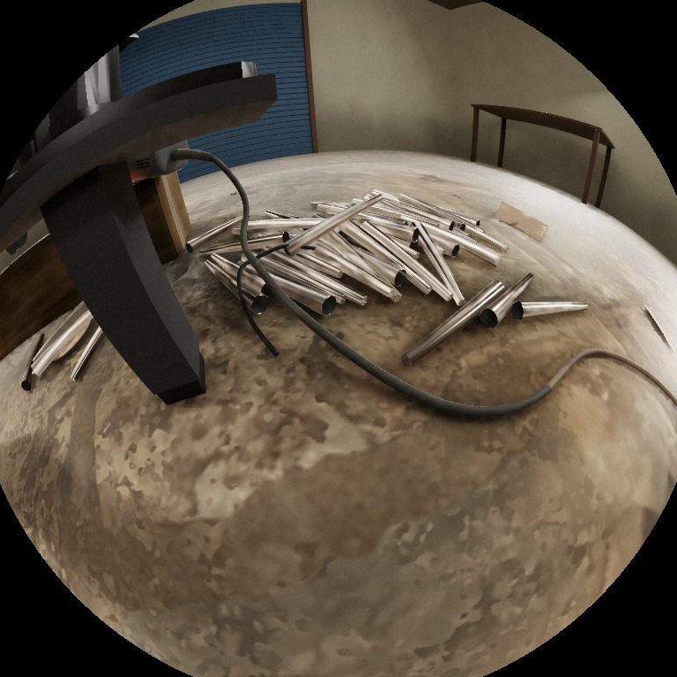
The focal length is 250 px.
**Depth reading at the shiny tube at pixel (57,345) (m)?**
0.192 m

**I want the depth gap: how far behind the grey cord at pixel (288,304) is the steel tube at pixel (226,226) (m)?**
0.208 m

**Checking: how far is the surface at (112,243) from my camera right now (m)?**
0.084 m

**Need depth of the surface at (234,365) from the camera. Use m.**
0.194 m

**Which is further off, the surface at (277,295) or the surface at (335,429)?**
The surface at (277,295)

**How far does the grey cord at pixel (288,304) sit from the shiny tube at pixel (57,345) (m)?**
0.346 m

